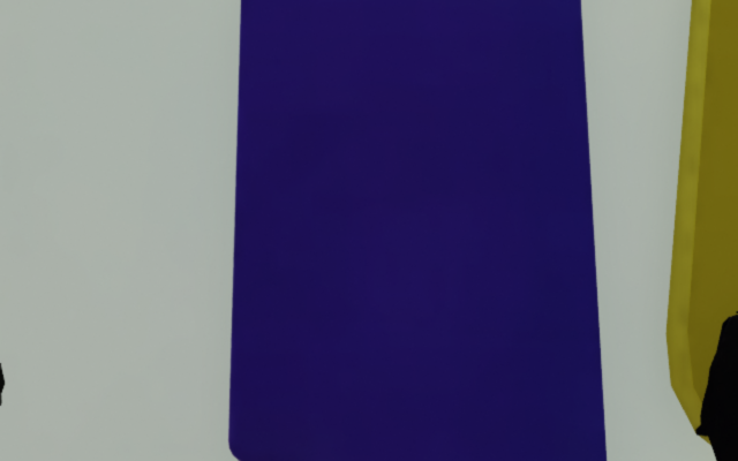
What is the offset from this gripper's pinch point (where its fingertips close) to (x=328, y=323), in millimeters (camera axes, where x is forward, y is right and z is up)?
(34, -4, 0)

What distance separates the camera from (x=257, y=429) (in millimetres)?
104

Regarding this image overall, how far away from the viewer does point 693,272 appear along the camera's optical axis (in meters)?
0.122

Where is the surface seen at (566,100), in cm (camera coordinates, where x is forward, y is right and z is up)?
(11.4, 3.4, 2.2)

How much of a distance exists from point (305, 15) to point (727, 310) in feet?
0.306

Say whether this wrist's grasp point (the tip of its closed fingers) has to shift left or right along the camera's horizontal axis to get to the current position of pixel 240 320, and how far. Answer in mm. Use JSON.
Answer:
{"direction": "left", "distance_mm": 19}

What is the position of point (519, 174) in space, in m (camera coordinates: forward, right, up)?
(0.112, 0.025, 0.009)

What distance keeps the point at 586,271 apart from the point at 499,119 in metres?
0.029

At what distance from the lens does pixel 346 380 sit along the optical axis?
0.105 metres

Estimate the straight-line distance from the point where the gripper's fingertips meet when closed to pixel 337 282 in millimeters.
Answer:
36

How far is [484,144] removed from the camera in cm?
11.3

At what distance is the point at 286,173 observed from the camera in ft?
0.370

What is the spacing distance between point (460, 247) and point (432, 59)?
3.4 centimetres

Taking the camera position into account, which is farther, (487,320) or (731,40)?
(731,40)

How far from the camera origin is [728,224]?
0.407 feet

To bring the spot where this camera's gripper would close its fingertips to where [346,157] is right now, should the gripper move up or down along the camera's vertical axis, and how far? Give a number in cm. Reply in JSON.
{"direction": "up", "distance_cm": 2.8}

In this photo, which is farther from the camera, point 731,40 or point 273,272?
point 731,40

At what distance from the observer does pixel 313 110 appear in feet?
0.377

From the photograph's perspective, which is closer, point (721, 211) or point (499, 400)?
point (499, 400)

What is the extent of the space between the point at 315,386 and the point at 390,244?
26 millimetres

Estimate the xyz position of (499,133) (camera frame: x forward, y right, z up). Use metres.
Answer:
(0.113, 0.022, 0.017)

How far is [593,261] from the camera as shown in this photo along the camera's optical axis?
0.109m

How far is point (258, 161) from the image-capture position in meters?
0.113

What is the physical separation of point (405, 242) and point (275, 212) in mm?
22
